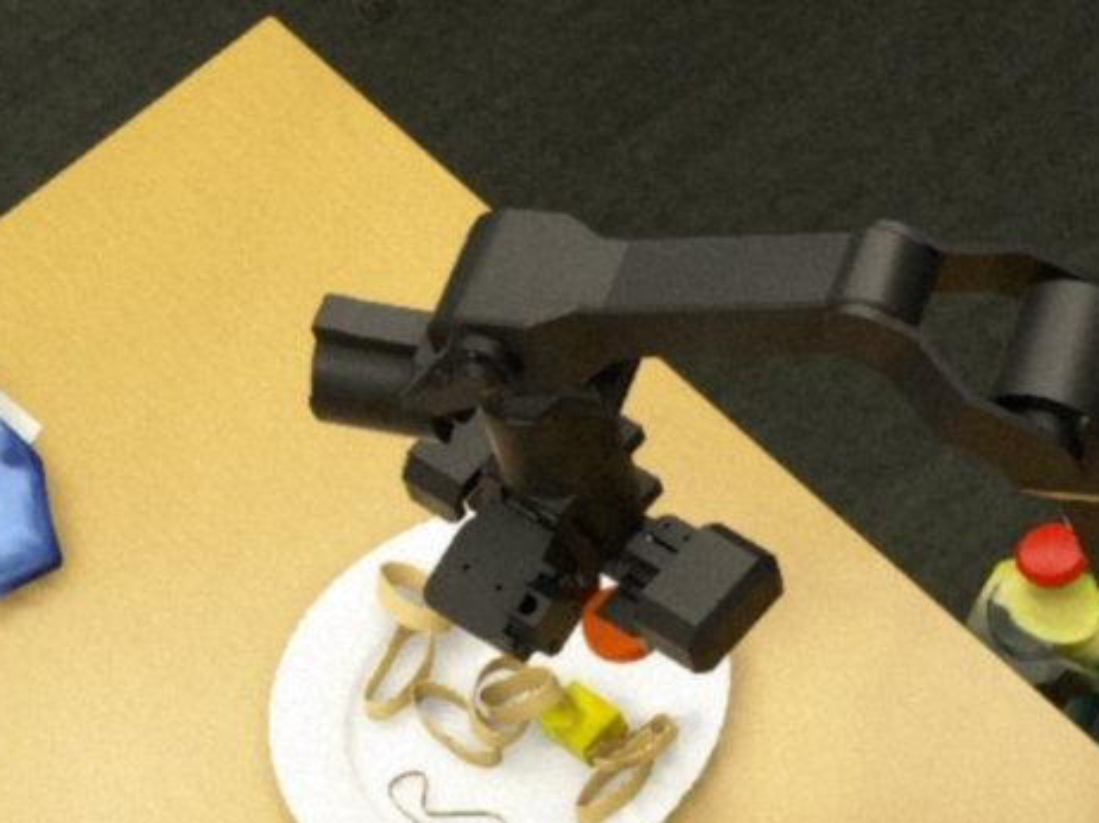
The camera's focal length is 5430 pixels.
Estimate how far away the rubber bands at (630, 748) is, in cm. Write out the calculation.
True size ≈ 4.3 cm
Endpoints: (597, 765), (677, 725)
Size in the image = sqrt((677 - 597)^2 + (765 - 725)^2) = 89 px
Depth = focal length * true size / size in the image = 5430 * 4.3 / 89 = 262.3 cm
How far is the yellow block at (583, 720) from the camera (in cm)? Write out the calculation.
True size ≈ 3.0 cm
Endpoints: (560, 746), (604, 699)
Size in the image = sqrt((604 - 560)^2 + (746 - 699)^2) = 64 px
Depth = focal length * true size / size in the image = 5430 * 3.0 / 64 = 254.5 cm
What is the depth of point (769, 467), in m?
2.642
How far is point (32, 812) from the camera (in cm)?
263.8
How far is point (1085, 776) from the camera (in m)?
2.493
